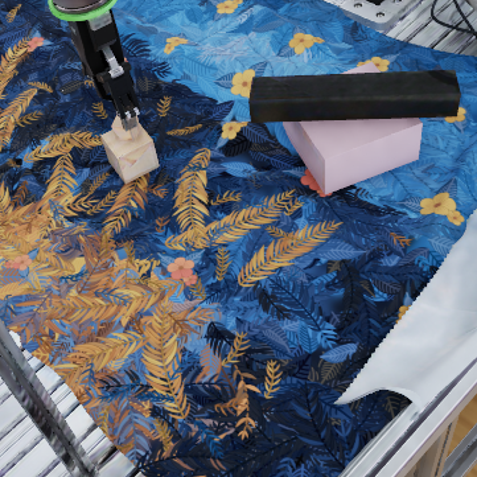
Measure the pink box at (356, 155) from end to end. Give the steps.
Physical span ≈ 16.3 cm
Edge pixels: (301, 157), (418, 154)
Span in the image = √((418 - 301)² + (157 - 154)²) = 117 px
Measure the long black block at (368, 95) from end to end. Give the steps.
Physical span ≈ 27.7 cm
Edge pixels: (248, 99), (460, 93)
Span in the image = √((460 - 248)² + (99 - 93)²) = 212 px
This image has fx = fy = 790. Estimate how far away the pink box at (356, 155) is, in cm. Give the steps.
Depth = focal length × physical span / span in the image = 790 × 16.3 / 117 = 110.1 cm
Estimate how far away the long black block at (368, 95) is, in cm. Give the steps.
Depth = focal length × physical span / span in the image = 790 × 27.7 / 212 = 103.2 cm
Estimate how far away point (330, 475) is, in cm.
88.0
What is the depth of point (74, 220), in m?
1.174
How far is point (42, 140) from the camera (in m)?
1.289
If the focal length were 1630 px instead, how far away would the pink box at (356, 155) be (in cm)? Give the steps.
Depth = focal length × physical span / span in the image = 1630 × 16.3 / 117 = 227.1 cm
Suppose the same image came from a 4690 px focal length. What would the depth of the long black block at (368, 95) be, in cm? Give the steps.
Depth = focal length × physical span / span in the image = 4690 × 27.7 / 212 = 612.8 cm
